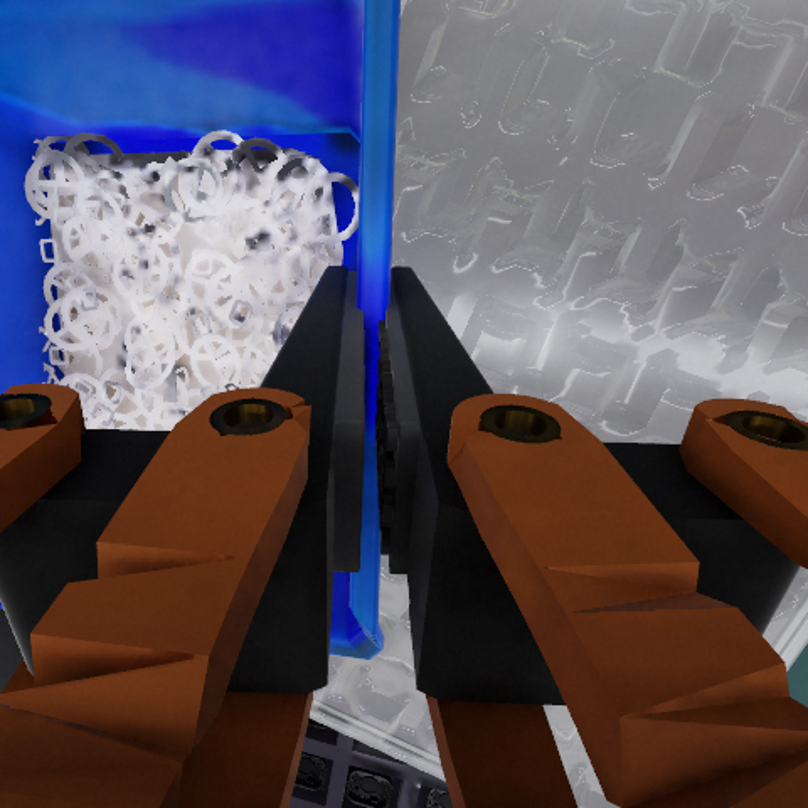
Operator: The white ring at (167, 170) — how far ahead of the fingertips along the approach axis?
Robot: 4.1 cm
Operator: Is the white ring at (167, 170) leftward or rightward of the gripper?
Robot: left
